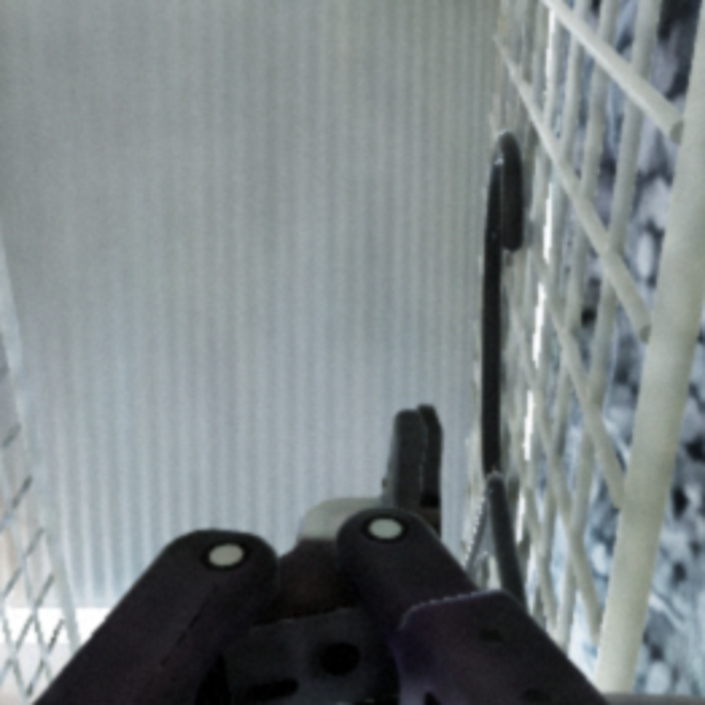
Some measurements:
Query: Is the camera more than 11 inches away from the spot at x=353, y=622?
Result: no
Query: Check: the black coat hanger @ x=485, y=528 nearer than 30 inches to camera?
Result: yes
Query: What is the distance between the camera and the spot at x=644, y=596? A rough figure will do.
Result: 6 inches
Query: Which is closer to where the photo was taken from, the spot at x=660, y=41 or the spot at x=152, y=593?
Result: the spot at x=152, y=593
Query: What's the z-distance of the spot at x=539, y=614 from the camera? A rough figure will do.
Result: 9 inches
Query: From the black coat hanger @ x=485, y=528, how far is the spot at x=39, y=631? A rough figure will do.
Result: 10 inches
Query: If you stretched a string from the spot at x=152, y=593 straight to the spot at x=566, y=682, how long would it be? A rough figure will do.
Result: 2 inches
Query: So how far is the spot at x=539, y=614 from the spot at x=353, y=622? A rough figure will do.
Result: 5 inches
